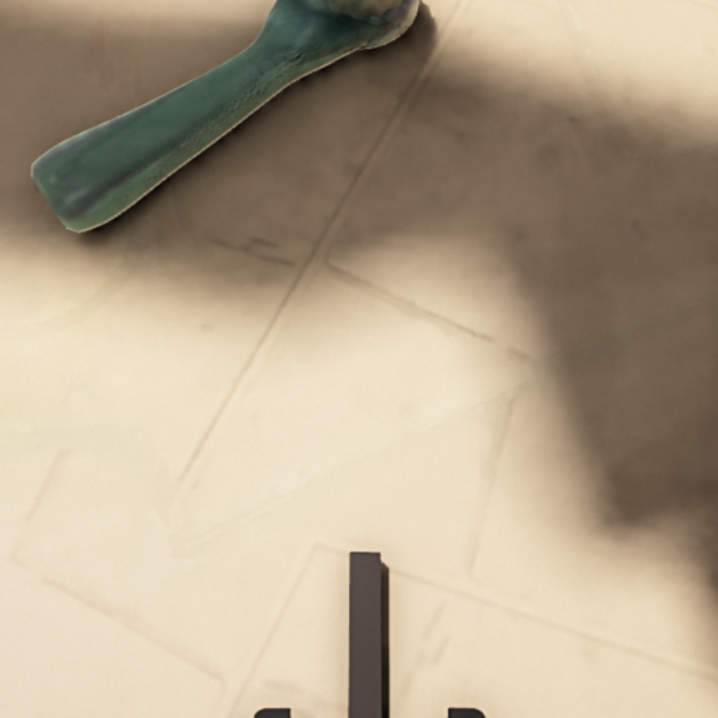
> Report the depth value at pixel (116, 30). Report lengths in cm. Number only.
23.7
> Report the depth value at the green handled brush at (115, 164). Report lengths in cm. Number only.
19.8
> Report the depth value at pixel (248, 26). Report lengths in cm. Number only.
23.8
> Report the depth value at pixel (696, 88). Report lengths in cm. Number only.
22.7
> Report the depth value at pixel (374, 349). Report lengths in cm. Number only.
19.0
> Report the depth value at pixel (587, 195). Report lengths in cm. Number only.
21.0
